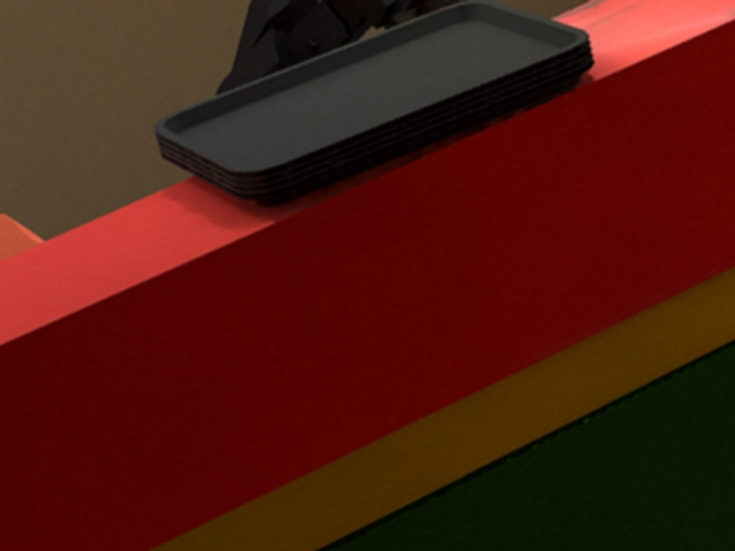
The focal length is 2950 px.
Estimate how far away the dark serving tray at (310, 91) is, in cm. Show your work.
Real size ≈ 48.4 cm
Opposite edges: (192, 153), (543, 16)
Size in the image = sqrt((543 - 192)^2 + (153 - 16)^2) = 377 px
Distance = focal length * real size / size in the image = 2950 * 48.4 / 377 = 378.7 cm
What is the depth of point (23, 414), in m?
3.32
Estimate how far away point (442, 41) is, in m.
3.73
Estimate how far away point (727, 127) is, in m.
3.66
